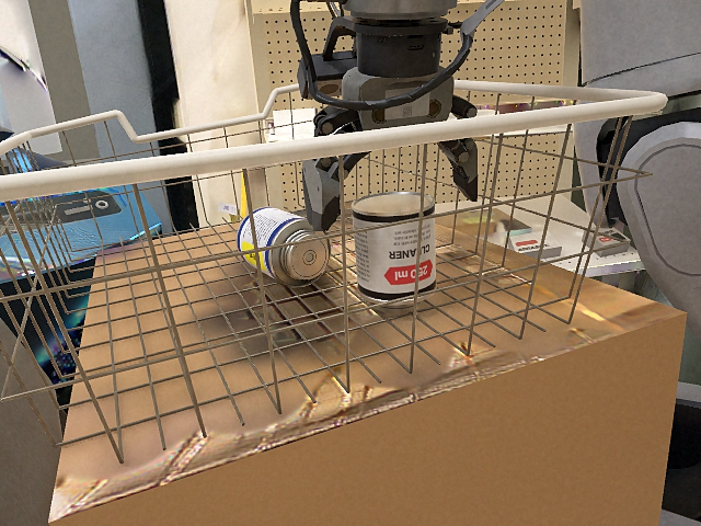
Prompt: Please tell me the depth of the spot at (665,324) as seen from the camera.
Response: around 0.400m

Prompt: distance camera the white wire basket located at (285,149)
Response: around 0.249m

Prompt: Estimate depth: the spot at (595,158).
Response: around 0.688m

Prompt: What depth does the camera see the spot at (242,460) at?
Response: around 0.290m

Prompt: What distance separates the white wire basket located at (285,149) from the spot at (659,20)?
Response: around 0.558m

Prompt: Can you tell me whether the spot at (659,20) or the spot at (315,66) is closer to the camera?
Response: the spot at (315,66)

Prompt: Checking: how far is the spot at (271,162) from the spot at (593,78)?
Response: around 0.585m

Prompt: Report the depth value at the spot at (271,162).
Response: around 0.250m

